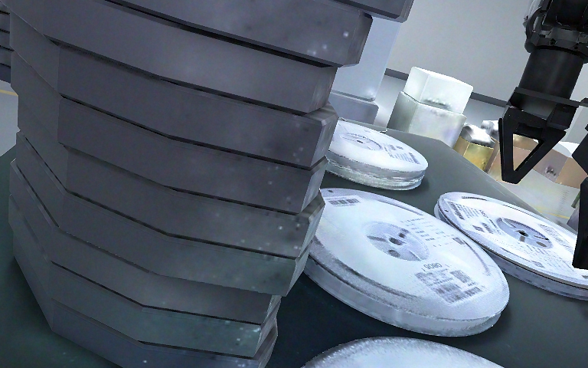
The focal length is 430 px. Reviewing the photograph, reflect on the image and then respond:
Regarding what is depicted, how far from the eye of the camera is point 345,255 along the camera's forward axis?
11.65 inches

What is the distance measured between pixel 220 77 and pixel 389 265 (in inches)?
8.14

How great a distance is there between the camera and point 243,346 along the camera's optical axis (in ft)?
0.60

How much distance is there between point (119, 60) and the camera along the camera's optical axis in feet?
0.45

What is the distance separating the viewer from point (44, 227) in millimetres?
181

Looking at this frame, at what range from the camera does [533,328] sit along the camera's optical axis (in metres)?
0.30

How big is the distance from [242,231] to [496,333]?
0.22 m

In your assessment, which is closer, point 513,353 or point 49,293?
point 49,293

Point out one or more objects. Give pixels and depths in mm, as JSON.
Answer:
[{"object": "white reel", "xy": [409, 255], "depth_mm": 324}]

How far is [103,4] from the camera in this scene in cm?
13.3

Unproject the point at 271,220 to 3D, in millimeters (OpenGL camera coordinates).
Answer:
(-8, -13, -156)

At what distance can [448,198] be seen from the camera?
476 millimetres

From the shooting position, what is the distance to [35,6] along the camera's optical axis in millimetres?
146

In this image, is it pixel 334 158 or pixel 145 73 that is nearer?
pixel 145 73

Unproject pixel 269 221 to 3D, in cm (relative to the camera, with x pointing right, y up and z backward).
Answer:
(-0.9, -1.3, -15.6)

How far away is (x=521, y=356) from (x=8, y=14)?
21.21 inches

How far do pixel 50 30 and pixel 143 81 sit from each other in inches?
1.42

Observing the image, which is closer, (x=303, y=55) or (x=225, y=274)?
(x=303, y=55)
